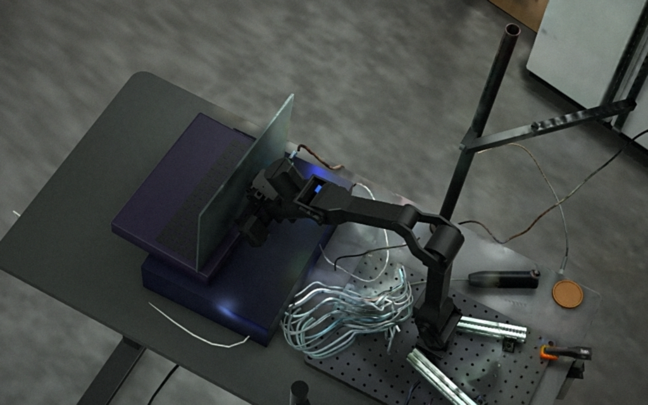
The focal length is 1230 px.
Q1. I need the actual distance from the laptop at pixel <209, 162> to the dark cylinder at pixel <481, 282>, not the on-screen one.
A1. 64cm

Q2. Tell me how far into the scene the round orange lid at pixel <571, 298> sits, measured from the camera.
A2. 268cm

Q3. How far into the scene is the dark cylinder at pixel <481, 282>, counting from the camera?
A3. 266cm

